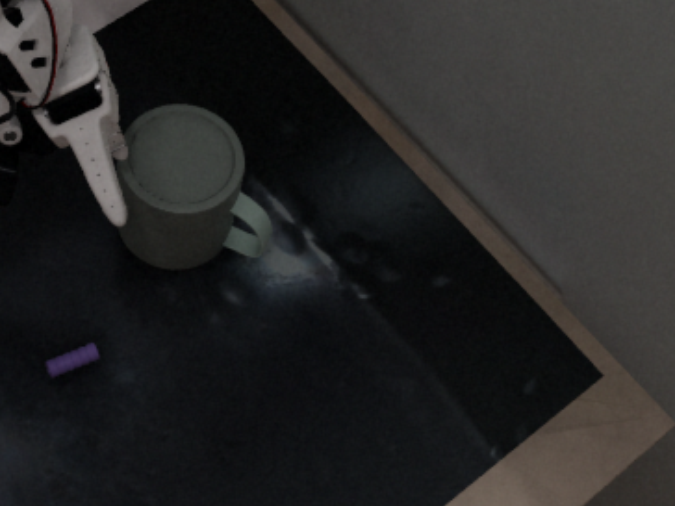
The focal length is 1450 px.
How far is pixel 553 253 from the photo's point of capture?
1.08 meters

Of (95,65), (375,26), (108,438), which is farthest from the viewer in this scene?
(375,26)

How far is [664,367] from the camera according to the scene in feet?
3.44

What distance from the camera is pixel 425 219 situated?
112.0 centimetres

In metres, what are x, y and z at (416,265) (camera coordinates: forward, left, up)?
(1.100, -0.059, -0.010)

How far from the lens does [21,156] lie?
1089mm

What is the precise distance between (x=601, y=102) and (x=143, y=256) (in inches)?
13.49

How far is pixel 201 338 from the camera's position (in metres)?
1.04

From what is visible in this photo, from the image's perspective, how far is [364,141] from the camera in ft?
3.75

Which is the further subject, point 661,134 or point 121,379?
point 121,379

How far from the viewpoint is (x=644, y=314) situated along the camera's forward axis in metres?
1.03

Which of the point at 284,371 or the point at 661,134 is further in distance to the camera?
the point at 284,371

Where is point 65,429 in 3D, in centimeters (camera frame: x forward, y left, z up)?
(99.8, 18.9, -12.2)

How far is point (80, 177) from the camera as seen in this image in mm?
1089

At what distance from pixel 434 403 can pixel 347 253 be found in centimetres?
13.3

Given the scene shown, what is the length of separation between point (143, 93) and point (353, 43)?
0.17 meters

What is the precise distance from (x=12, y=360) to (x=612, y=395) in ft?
1.44
